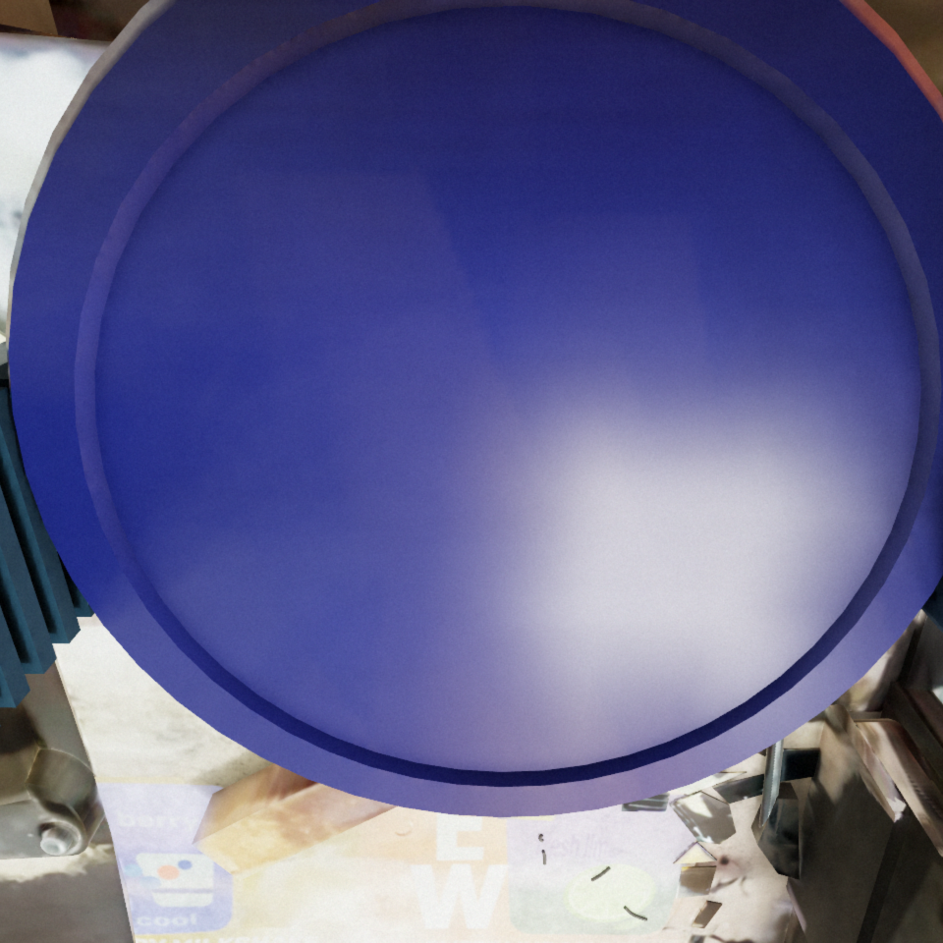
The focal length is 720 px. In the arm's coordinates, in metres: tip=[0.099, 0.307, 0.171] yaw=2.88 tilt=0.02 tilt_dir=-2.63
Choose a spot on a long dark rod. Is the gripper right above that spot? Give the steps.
Long dark rod: pixel (773, 813)
Going straight down, the gripper lands at: (493, 244)
Gap right in the image ≈ 0.171 m
Gap up in the image ≈ -0.338 m
Image right, in the arm's axes = (cos(yaw), sin(yaw)) = (cos(2.88), sin(2.88)) = (-0.966, 0.259)
Image up, in the arm's axes = (-sin(yaw), cos(yaw)) = (-0.259, -0.966)
Move = gap right × image right + gap up × image up = 0.171 × (-0.966, 0.259) + (-0.338) × (-0.259, -0.966) = (-0.078, 0.371) m
Target = tip + move = (0.099, 0.307) + (-0.078, 0.371) = (0.021, 0.678) m
Length of the move = √((-0.078)² + 0.371²) = 0.379 m
Lined up (within 0.02 m)? 0.379 ≥ 0.02, so no
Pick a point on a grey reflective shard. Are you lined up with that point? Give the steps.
Grey reflective shard: pixel (698, 804)
Going straight down, the gripper lands at: (493, 244)
Gap right in the image ≈ 0.129 m
Gap up in the image ≈ -0.342 m
Image right, in the arm's axes = (cos(yaw), sin(yaw)) = (cos(2.88), sin(2.88)) = (-0.966, 0.259)
Image up, in the arm's axes = (-sin(yaw), cos(yaw)) = (-0.259, -0.966)
Move = gap right × image right + gap up × image up = 0.129 × (-0.966, 0.259) + (-0.342) × (-0.259, -0.966) = (-0.036, 0.364) m
Target = tip + move = (0.099, 0.307) + (-0.036, 0.364) = (0.063, 0.671) m
Length of the move = √((-0.036)² + 0.364²) = 0.366 m
Lined up (within 0.02 m)? 0.366 ≥ 0.02, so no
